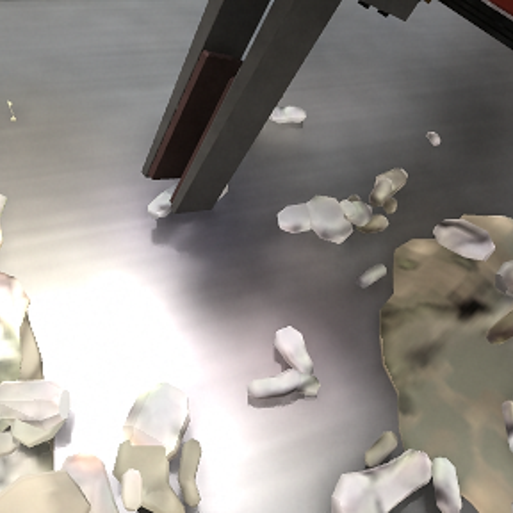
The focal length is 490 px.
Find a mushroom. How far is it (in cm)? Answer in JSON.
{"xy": [161, 410], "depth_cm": 14.7}
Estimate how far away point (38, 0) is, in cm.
28.8
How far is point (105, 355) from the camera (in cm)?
16.8
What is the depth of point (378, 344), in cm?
18.9
